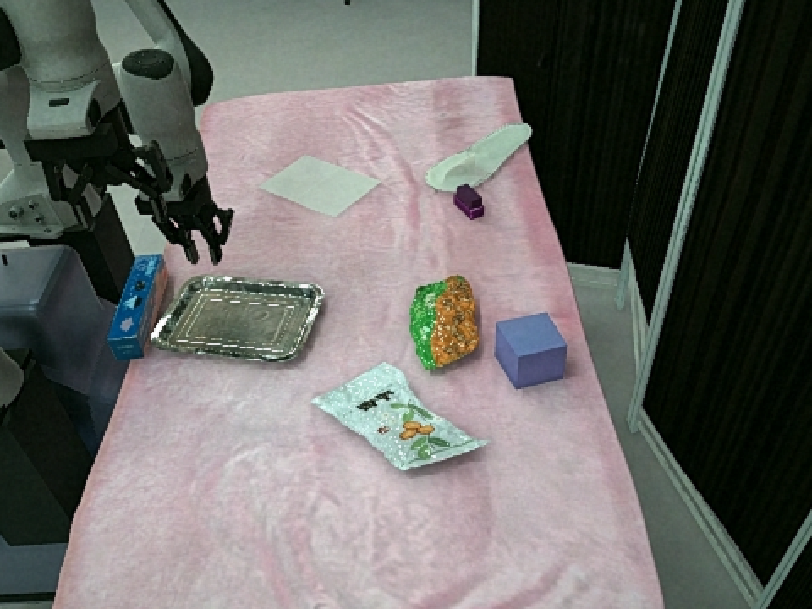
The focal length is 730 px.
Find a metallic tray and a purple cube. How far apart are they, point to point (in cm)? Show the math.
Metallic tray: at (259, 327), depth ≈ 121.0 cm
Purple cube: at (528, 361), depth ≈ 103.0 cm
Gap in the image plane ≈ 40.8 cm
Depth gap = 121.0 - 103.0 = 18.0 cm
Total distance = sqrt(gap in the image plane^2 + depth gap^2) = sqrt(40.8^2 + 18.0^2) = 44.6 cm
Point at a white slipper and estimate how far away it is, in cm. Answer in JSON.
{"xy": [469, 168], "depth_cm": 146.4}
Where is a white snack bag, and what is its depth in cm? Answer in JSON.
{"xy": [391, 428], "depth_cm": 99.2}
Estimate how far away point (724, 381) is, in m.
1.425
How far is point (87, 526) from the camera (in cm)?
96.1
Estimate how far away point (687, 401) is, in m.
1.577
